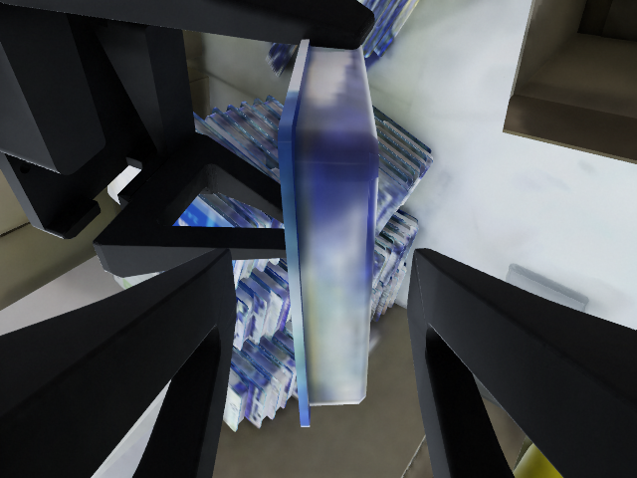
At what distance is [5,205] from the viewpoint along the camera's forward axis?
0.459m

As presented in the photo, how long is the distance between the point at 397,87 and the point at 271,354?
28.8 centimetres

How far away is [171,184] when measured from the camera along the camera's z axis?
0.572 ft

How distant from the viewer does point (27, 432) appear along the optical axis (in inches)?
1.10

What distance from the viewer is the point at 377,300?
0.531 metres

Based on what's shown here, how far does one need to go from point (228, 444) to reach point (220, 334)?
43.5cm

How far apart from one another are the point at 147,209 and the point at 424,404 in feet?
0.411

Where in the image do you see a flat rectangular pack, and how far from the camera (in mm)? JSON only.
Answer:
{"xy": [340, 155], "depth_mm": 65}

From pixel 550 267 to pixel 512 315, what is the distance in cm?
46.3

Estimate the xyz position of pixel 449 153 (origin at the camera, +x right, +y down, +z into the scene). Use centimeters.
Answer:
(13.0, -8.5, 46.1)

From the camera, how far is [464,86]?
16.53 inches

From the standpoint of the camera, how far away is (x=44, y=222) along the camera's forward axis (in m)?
0.163

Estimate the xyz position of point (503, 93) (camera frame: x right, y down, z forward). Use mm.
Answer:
(160, -127, 403)

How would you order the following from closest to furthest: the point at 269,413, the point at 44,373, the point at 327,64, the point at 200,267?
the point at 44,373 < the point at 200,267 < the point at 327,64 < the point at 269,413

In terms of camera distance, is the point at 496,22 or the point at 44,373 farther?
the point at 496,22

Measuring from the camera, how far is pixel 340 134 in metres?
0.067

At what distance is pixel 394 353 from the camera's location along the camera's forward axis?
1.794ft

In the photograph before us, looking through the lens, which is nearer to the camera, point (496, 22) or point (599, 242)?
point (496, 22)
